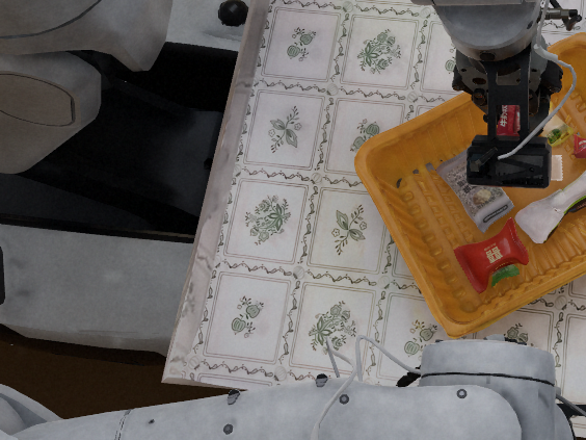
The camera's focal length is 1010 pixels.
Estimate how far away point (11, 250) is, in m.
1.48
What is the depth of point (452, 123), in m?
1.01
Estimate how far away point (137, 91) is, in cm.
155.2
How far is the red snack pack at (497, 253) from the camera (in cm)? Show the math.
True size ~ 6.3 cm
Opposite edges: (464, 272), (520, 241)
Apparent size = sqrt((520 - 464)**2 + (272 - 241)**2) = 64 px
Depth = focal length * true size / apparent size = 1010 * 6.3 / 64 = 99.4 cm
